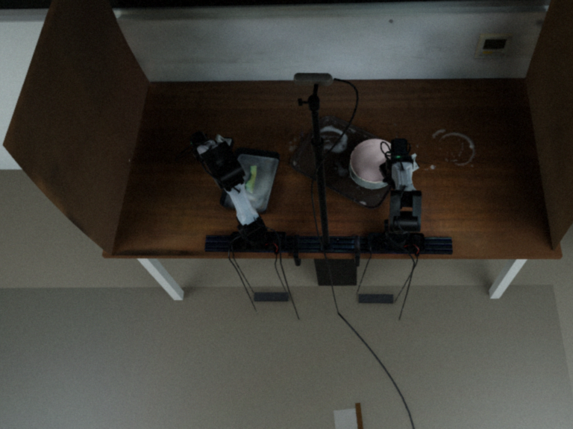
Q1. Looking at this photo, what's the depth of pixel (250, 217)? Roughly is fine. Reply in plain English.
A1. Pixel (250, 217) is at a depth of 6 feet.

Q2. How far back from the lens is pixel (561, 154)? Roughly is fine. Reply in plain English.
A2. The scene depth at pixel (561, 154) is 6 feet.

Q3. Is pixel (34, 89) at less than 9.9 feet from the camera? True or false?
A3. true

Q4. I want to know how far pixel (464, 233) is from the camera. Roughly is fine. Reply in plain English.
A4. The scene depth at pixel (464, 233) is 7 feet.

